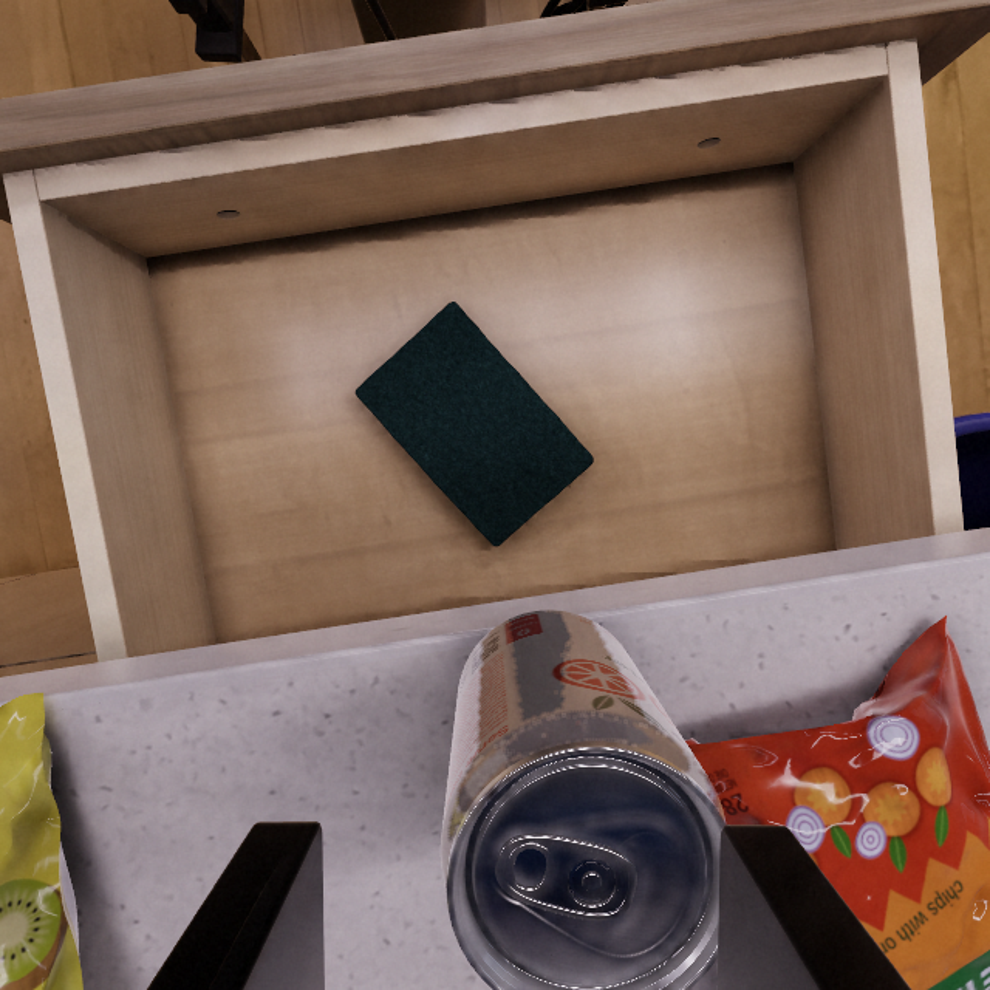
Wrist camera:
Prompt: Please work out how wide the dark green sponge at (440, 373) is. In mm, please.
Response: 68 mm

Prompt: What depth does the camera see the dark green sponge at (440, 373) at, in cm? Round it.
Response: 36 cm

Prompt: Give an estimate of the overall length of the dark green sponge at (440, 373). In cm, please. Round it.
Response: 11 cm

